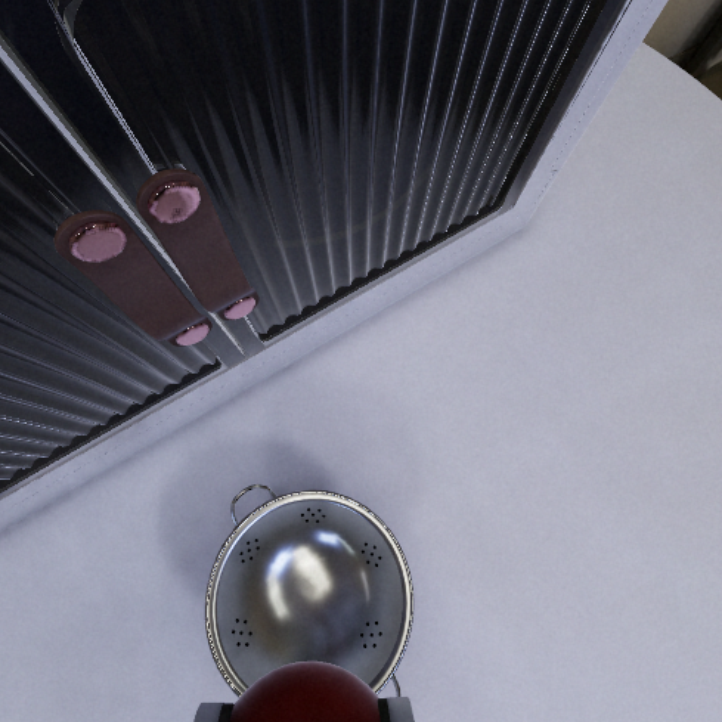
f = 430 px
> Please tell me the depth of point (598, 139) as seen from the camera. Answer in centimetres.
37cm
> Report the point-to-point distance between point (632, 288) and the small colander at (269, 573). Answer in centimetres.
31cm
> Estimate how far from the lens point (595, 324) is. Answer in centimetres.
32cm
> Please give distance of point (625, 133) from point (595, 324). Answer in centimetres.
17cm
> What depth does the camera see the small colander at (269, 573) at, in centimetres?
24cm
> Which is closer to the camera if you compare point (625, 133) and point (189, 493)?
Point (189, 493)
